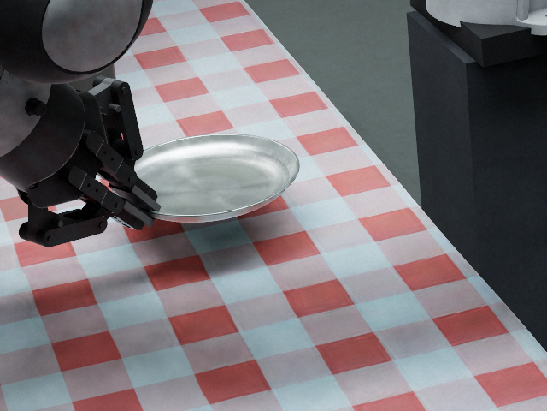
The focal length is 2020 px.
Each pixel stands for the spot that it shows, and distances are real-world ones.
[request] Calculate the distance from the spot at <380, 324> to the spot at <431, 76>.
[reply] ~0.53 meters
[request] Calculate the distance from the spot at <389, 366> to the spot at <526, 29>.
[reply] ~0.51 meters
[request] Calculate the distance from the spot at <384, 250> to the spot at <255, 32>.
[reply] ~0.46 meters
[request] distance camera the spot at <19, 390>
[reply] ~1.31 meters
[request] the spot at <255, 32> vs the spot at <380, 324>, which is further away
[reply] the spot at <255, 32>
[request] Please report the distance between the lens and the spot at <384, 250>.
[reply] ~1.43 meters
[request] Estimate the distance from the camera to the spot at <431, 76>.
[reply] ~1.82 meters
[request] Farther one, the spot at <389, 366> or the spot at <526, 29>?
[reply] the spot at <526, 29>
